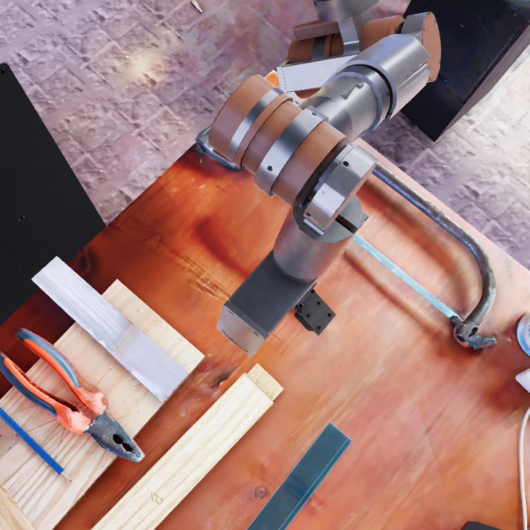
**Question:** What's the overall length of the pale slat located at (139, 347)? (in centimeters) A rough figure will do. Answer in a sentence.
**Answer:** The real-world length of the pale slat located at (139, 347) comes to approximately 21cm.

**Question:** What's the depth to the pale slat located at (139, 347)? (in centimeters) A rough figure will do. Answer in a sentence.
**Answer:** By my estimate, the pale slat located at (139, 347) is 78cm from the camera.

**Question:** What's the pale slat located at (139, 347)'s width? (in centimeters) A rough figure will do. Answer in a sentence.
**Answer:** The pale slat located at (139, 347) is approximately 4cm in width.

